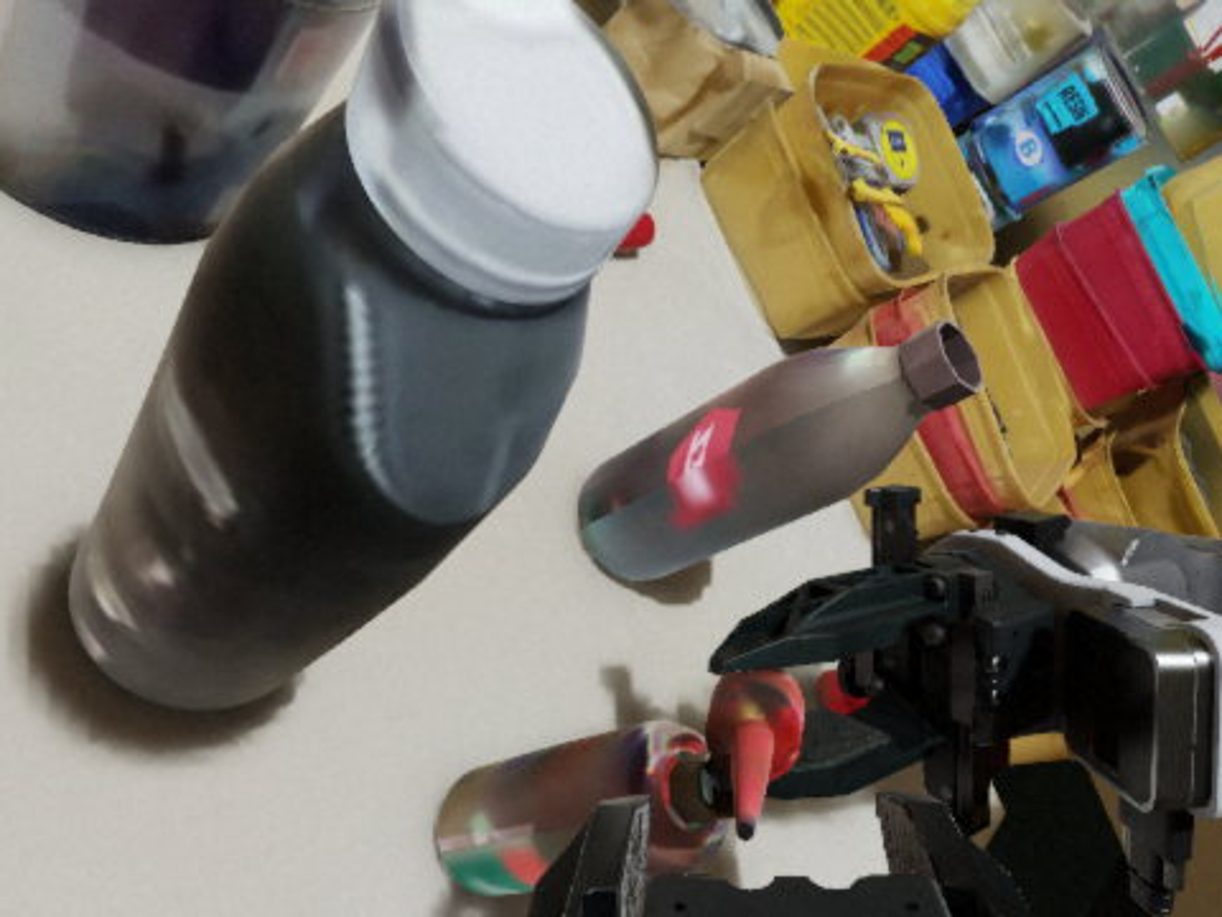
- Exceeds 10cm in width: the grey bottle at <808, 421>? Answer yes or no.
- no
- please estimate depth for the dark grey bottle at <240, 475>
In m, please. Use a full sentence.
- The camera is separated from the dark grey bottle at <240, 475> by 0.158m.
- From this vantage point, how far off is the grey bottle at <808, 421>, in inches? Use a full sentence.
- The grey bottle at <808, 421> has a depth from the camera of 12.9in.
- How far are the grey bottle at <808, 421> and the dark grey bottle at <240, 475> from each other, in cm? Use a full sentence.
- From the grey bottle at <808, 421> to the dark grey bottle at <240, 475> it is 20.9cm.
